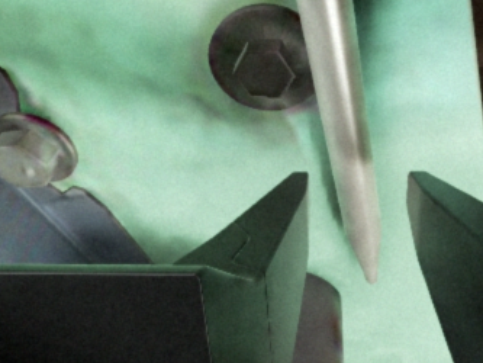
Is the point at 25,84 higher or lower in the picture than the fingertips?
In the picture, the point at 25,84 appears higher than the fingertips.
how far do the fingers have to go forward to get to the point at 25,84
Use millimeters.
Close to 16 mm.
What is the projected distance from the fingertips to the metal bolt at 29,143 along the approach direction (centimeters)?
It's 1.2 cm.
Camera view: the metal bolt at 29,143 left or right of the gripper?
Easy: left.
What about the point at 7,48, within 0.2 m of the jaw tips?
Yes
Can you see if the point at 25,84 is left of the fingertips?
Yes
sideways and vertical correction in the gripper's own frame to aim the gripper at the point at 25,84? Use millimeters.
It's 96 mm to the left and 22 mm up.
